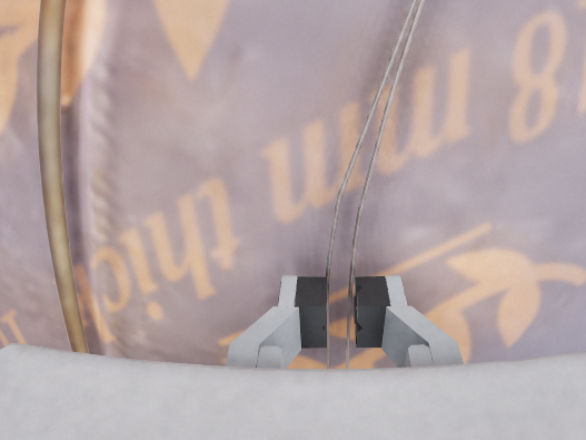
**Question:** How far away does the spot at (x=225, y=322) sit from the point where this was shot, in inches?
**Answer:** 6.5 inches

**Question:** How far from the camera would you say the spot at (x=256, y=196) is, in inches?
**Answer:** 5.4 inches

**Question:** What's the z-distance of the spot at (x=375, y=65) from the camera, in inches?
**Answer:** 4.5 inches

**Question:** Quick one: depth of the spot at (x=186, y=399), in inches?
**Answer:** 3.3 inches

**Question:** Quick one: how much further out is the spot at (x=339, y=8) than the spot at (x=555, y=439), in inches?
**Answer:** 1.7 inches

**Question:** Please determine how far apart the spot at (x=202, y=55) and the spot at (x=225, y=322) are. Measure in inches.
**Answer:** 4.0 inches

